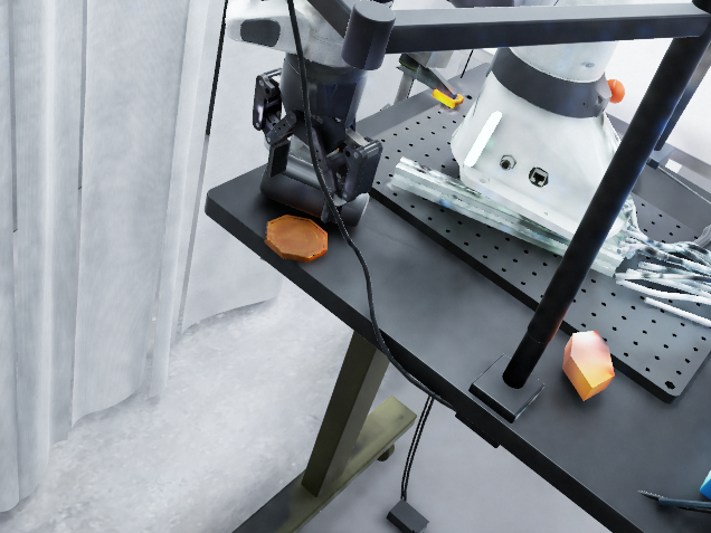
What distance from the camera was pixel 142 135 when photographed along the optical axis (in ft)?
4.108

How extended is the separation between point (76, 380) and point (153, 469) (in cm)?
23.3

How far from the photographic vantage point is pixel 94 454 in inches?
62.78

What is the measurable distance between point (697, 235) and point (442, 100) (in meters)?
0.371

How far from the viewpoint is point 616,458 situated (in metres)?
0.770

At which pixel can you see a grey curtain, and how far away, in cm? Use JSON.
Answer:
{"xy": [171, 40], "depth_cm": 116.0}

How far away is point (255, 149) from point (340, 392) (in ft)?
1.742

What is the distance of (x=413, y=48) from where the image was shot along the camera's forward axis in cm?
43.0

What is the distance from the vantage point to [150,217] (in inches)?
53.91

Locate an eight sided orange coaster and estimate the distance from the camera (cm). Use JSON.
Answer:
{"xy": [313, 240], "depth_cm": 87.8}

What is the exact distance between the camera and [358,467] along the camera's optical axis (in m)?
1.600

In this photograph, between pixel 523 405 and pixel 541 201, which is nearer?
pixel 523 405

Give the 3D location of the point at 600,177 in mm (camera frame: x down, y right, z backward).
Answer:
(-94, 259, -897)

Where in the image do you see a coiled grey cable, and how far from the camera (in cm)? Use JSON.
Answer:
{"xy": [657, 248], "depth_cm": 98.6}

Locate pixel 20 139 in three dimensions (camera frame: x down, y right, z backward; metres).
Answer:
(-0.147, -0.386, -0.977)

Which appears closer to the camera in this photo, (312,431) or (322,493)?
(322,493)

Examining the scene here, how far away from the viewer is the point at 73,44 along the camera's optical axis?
1.036 m

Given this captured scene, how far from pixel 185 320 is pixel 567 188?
108.3 centimetres

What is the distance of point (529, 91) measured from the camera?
883 mm

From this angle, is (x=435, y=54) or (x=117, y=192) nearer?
(x=435, y=54)
